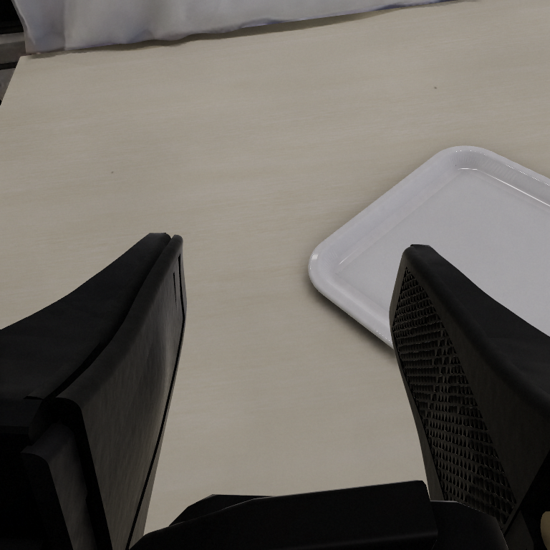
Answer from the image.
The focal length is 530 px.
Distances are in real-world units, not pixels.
Going straight from the point at (203, 146) to the point at (415, 23) covers 0.29 meters.
The point at (185, 439) lies at roughly 0.30 meters from the camera.
The camera sees the point at (498, 198) at a depth of 0.40 meters.
From the viewpoint of this photo, the point at (519, 1) is 0.60 meters away.
The estimated depth of the point at (203, 146) from the camera is 0.48 meters.
When the point at (84, 101) and the point at (326, 278) are compared by distance to the camera, the closer is the point at (326, 278).
Measured from the camera, the point at (415, 23) is 0.58 meters away.
